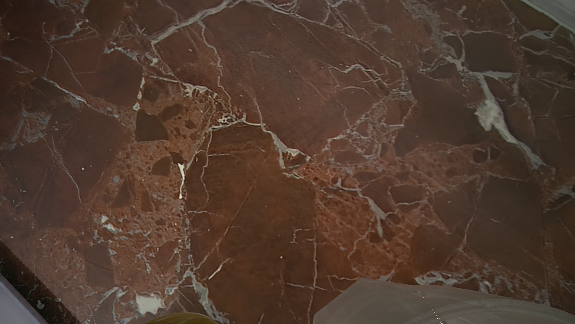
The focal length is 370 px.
What's the camera depth reading for the spot at (52, 266)?
A. 0.123 meters
B. 0.270 meters
C. 0.056 meters
B.
What is the distance between the spot at (52, 266) and the spot at (427, 240), measured point to point?
A. 0.275 meters
B. 0.534 meters
A.
I'd like the distance from the camera to the spot at (317, 135).
A. 0.287 meters
B. 0.145 meters
A.
Judge whether the spot at (427, 240) lies more than 0.2 meters away from the camera.
A. No
B. Yes
B.
What's the z-distance of the spot at (188, 34) from the camera?
A. 0.137 meters
B. 0.303 meters
C. 0.092 meters
D. 0.204 meters
B.
Are the camera and the spot at (317, 235) separated by more than 0.12 meters?
A. Yes
B. No
A.
what is distance of the spot at (336, 133) to the camera
A. 0.287 meters
B. 0.500 meters
A.
Under 0.5 meters from the camera, the spot at (306, 41)?
A. Yes
B. No
A.
